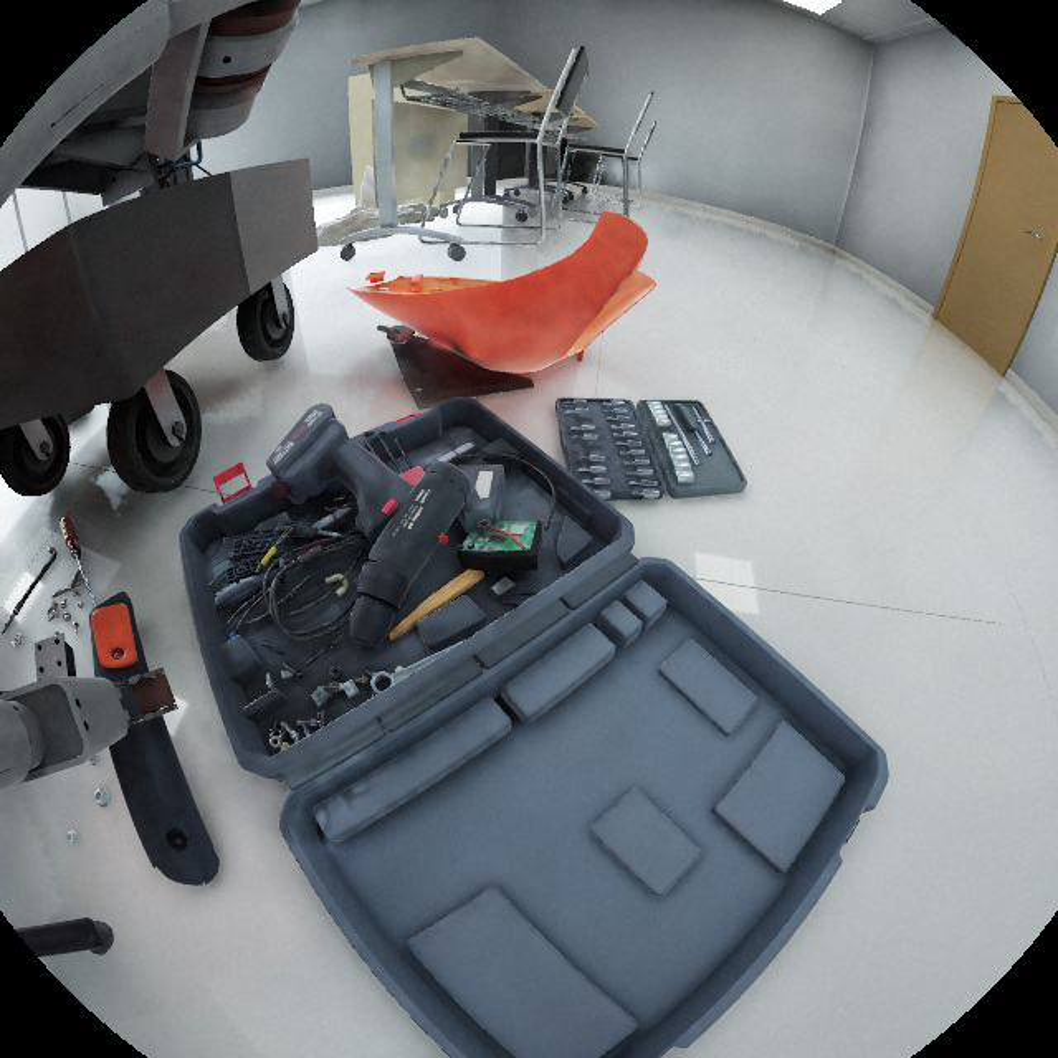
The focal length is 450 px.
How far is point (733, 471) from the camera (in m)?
0.567
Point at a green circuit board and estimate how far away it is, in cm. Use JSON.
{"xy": [500, 544], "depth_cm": 42.4}
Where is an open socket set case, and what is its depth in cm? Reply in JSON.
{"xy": [633, 465], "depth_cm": 56.0}
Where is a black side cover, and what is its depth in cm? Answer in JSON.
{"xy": [142, 769], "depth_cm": 22.5}
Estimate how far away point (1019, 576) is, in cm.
47.5
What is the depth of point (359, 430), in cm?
60.4
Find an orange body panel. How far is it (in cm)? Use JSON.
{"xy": [567, 293], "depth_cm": 48.1}
